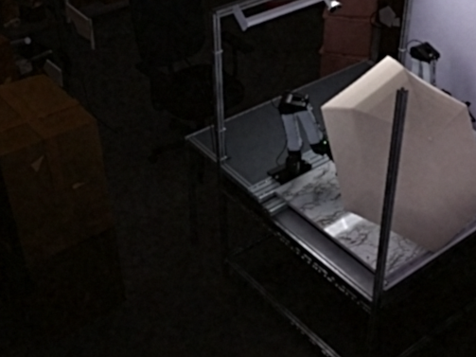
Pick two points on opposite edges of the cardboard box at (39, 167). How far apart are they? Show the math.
Real size: about 78.4 cm
Edge pixels: (26, 77), (53, 254)
Size in the image = sqrt((53 - 26)^2 + (254 - 77)^2) = 179 px
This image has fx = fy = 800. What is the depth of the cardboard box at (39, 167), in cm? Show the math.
Distance = focal length * real size / size in the image = 800 * 78.4 / 179 = 350.4 cm
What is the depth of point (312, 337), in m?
3.757
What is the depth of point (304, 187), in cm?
365.1
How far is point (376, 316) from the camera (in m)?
3.267
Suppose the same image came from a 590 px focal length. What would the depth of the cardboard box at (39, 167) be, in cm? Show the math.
Distance = focal length * real size / size in the image = 590 * 78.4 / 179 = 258.4 cm
